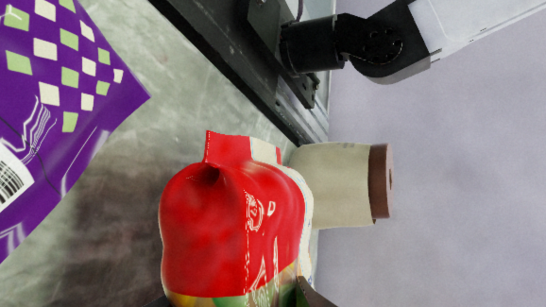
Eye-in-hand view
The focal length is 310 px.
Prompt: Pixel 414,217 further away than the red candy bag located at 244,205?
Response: Yep

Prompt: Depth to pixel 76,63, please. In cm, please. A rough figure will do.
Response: 12 centimeters

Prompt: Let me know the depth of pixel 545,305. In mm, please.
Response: 421 millimeters

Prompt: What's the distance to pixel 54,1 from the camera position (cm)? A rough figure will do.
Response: 12 centimeters

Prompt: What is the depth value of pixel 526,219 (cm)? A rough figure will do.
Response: 46 centimeters

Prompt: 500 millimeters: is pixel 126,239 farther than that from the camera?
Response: Nope

